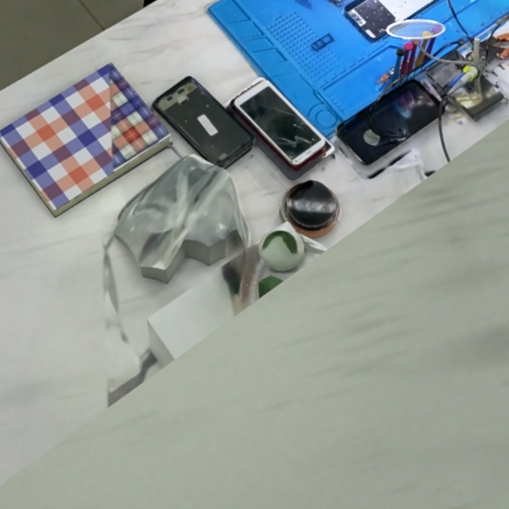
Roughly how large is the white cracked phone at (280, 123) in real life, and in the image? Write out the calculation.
Physical size ≈ 14.7 cm
Opposite edges: (247, 89), (311, 155)
Apparent size = sqrt((311 - 247)^2 + (155 - 89)^2) = 92 px
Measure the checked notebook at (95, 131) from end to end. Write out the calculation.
Physical size ≈ 21.3 cm
Opposite edges: (24, 176), (143, 101)
Apparent size = sqrt((143 - 24)^2 + (176 - 101)^2) = 141 px
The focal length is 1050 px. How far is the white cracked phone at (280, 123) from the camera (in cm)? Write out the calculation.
Distance = focal length * physical size / apparent size = 1050 * 14.7 / 92 = 167.8 cm
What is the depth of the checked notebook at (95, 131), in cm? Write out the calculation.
Distance = focal length * physical size / apparent size = 1050 * 21.3 / 141 = 158.6 cm
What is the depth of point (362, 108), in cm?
163.2
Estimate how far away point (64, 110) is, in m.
1.589
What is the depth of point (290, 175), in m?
1.571
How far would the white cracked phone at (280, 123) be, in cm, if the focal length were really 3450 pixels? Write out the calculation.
Distance = focal length * physical size / apparent size = 3450 * 14.7 / 92 = 551.2 cm
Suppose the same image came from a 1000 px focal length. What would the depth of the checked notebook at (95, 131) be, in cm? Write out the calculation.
Distance = focal length * physical size / apparent size = 1000 * 21.3 / 141 = 151.1 cm
